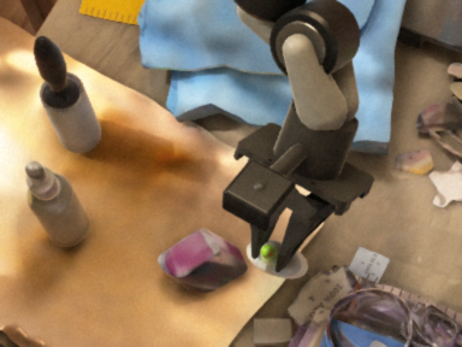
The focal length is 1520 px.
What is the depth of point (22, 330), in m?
1.395
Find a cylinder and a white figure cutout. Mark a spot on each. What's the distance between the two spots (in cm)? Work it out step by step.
Cylinder: pixel (63, 100), depth ≈ 136.5 cm
White figure cutout: pixel (461, 183), depth ≈ 142.5 cm
Difference across the image ≈ 37.1 cm
Depth difference = 142.5 − 136.5 = 6.0 cm
Total distance = √(difference across the image² + depth difference²) = √(37.1² + 6.0²) = 37.6 cm
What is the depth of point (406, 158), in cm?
144.0
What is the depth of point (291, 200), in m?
1.164
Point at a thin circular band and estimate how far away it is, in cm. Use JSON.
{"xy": [362, 292], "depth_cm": 133.5}
